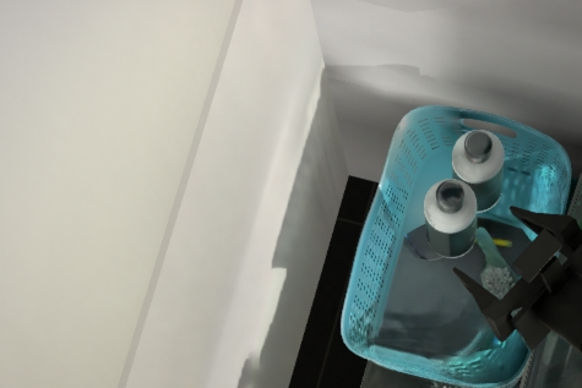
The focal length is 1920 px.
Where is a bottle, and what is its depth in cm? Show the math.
Position in the image: (460, 227)
Edge pixels: (425, 218), (476, 218)
Span in the image = 476 - 425 = 51 px
Real span ≈ 5.0 cm
Distance from the camera = focal length × real span / span in the image = 1920 × 5.0 / 51 = 188.2 cm
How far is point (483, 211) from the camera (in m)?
1.983
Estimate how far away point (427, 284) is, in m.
1.968
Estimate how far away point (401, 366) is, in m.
1.871
